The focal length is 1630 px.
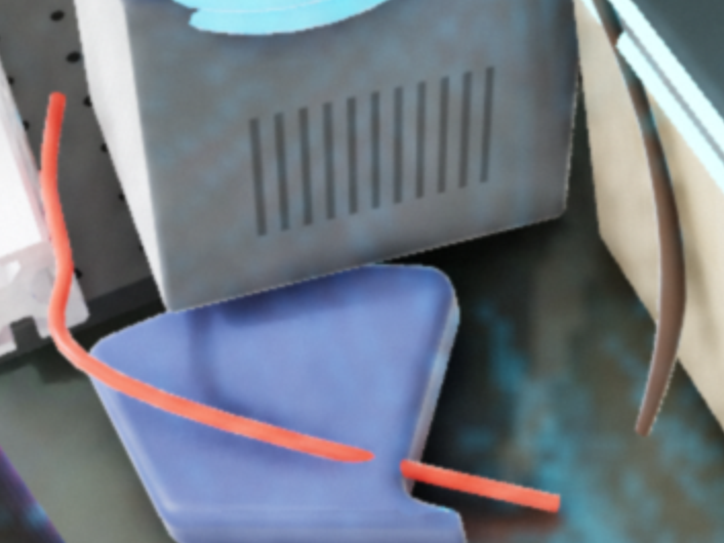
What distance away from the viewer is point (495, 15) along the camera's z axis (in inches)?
17.92

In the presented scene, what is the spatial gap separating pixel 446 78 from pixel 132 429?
0.14 m

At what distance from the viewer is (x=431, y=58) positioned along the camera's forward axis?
458mm

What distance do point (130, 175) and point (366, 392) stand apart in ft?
0.32

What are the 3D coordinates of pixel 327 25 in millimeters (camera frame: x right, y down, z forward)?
(-9, -65, 438)

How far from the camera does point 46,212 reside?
50.3 cm

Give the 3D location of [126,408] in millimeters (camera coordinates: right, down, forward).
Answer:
(-68, 40, 488)

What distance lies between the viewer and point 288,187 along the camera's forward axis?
0.47 meters

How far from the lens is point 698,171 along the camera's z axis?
39.5 centimetres

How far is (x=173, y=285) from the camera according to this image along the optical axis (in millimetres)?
484

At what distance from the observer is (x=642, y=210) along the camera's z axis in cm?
45.9

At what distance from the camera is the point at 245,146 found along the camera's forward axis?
0.46m

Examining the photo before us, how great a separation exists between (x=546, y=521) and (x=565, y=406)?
39 mm

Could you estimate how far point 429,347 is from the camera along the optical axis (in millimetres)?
483

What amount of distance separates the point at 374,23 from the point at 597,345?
12.6 cm

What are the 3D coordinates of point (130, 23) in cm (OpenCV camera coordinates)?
(-5.7, -6.2, 41.8)
